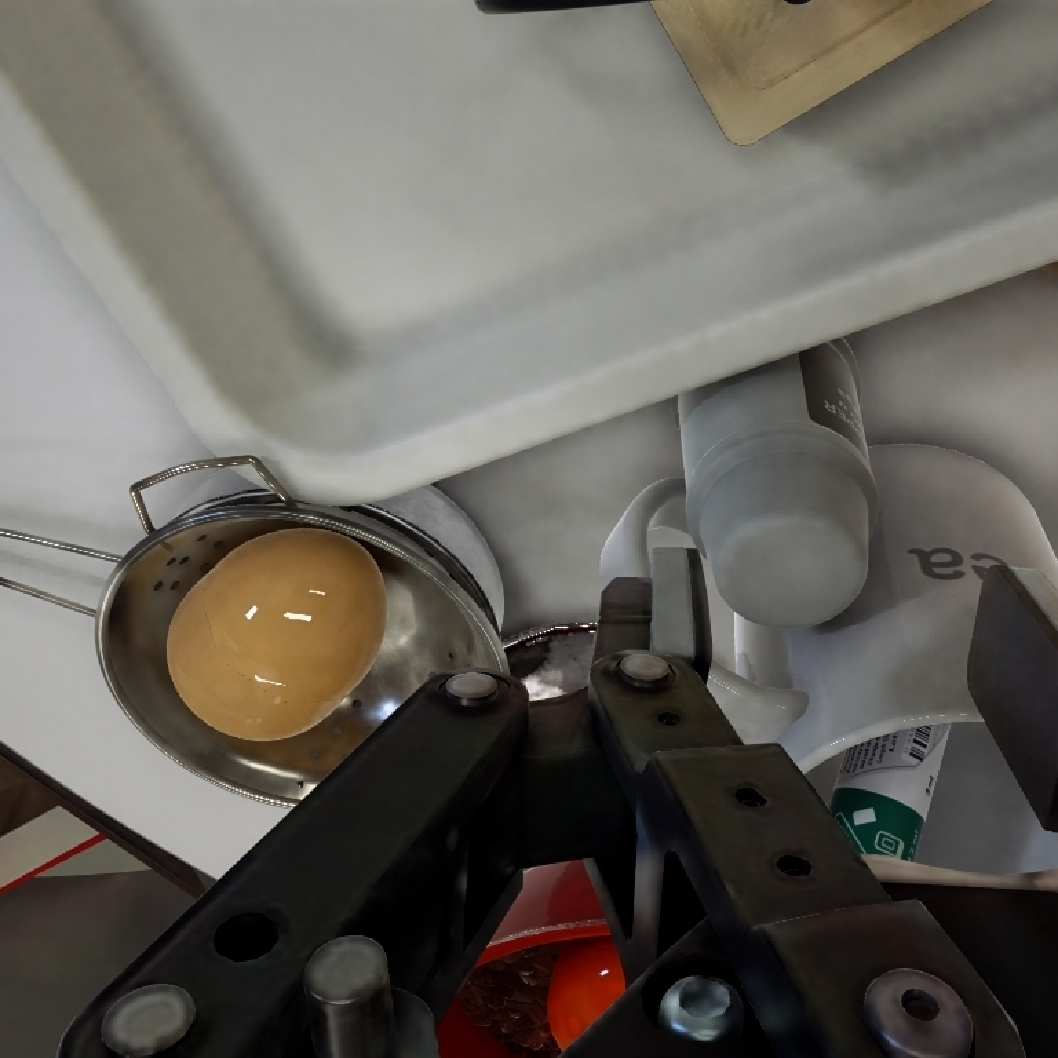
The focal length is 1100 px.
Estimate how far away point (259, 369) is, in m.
0.241
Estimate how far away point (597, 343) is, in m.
0.231
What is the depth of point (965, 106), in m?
0.221
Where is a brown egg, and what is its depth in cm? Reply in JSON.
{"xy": [244, 678], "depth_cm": 25.1}
